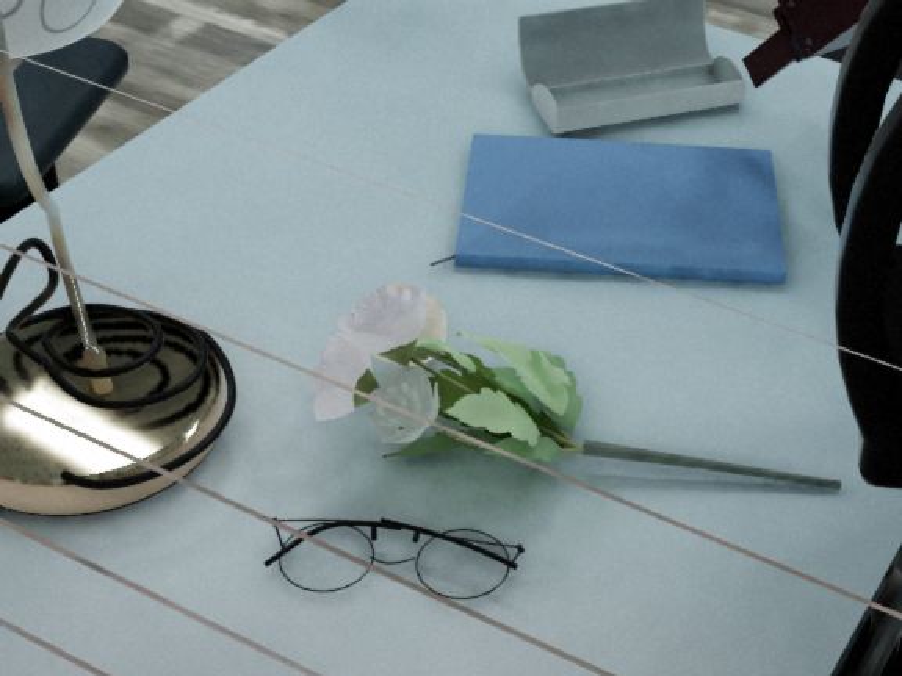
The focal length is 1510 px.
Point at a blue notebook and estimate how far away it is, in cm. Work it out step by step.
Pixel: (530, 193)
Opposite edges: (463, 199), (779, 217)
Size in the image = sqrt((779 - 463)^2 + (217 - 199)^2) = 317 px
True size: about 21.1 cm
Distance from the camera = focal length * true size / size in the image = 1510 * 21.1 / 317 = 100.5 cm
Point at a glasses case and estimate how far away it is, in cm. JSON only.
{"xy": [639, 47], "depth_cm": 115.7}
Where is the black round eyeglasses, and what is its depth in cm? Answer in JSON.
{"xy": [470, 568], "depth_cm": 76.6}
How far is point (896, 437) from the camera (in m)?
0.525
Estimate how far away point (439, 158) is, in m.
1.063
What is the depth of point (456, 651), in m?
0.730
